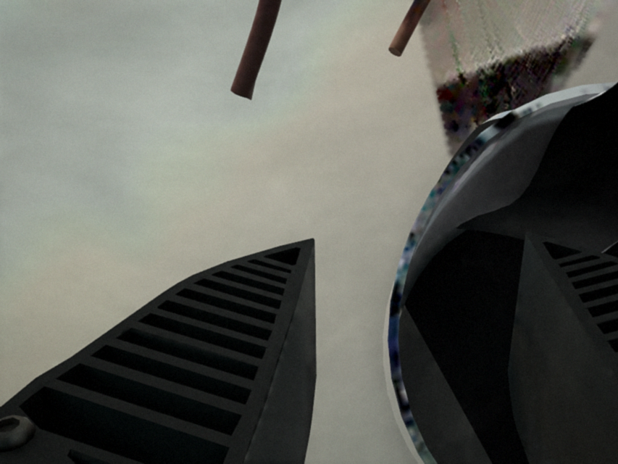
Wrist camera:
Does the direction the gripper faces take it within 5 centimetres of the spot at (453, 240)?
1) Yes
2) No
1) Yes
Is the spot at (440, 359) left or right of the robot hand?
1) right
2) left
1) right
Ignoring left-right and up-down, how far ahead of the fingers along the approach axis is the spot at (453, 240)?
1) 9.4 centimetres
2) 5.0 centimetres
1) 9.4 centimetres
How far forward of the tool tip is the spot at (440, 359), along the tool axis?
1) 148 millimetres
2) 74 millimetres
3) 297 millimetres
2) 74 millimetres
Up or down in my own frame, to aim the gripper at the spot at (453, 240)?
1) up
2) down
2) down
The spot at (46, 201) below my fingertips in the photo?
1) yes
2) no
2) no
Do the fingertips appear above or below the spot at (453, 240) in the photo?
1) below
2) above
1) below
